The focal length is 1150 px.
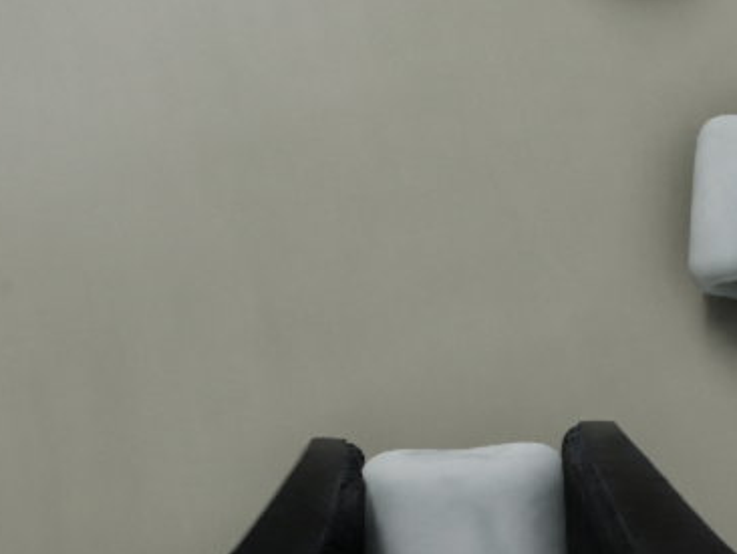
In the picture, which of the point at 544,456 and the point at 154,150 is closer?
the point at 544,456

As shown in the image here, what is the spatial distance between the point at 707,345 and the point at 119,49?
10.2 centimetres

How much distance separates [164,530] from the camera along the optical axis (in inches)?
6.66

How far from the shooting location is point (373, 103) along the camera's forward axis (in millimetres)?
180

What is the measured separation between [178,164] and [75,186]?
1.6 centimetres

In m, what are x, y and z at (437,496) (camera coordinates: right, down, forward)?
(0.006, 0.020, 0.106)

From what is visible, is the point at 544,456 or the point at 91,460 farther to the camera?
the point at 91,460

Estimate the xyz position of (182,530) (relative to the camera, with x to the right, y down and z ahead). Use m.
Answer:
(-0.027, 0.037, 0.169)

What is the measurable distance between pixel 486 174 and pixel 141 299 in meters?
0.056

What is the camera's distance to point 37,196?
0.180 metres

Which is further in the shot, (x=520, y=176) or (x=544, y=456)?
(x=520, y=176)

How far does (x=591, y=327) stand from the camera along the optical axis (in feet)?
0.563

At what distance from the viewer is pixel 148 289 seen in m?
0.176

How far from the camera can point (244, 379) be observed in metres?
0.173

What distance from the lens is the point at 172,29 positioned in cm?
18.5

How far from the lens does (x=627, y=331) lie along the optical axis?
17.1 centimetres

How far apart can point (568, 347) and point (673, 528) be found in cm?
8.0

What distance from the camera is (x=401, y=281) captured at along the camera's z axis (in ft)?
0.573

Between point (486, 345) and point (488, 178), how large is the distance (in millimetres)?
26

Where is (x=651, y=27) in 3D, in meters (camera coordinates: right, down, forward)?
(0.045, -0.040, 0.181)

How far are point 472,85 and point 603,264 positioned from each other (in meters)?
0.035
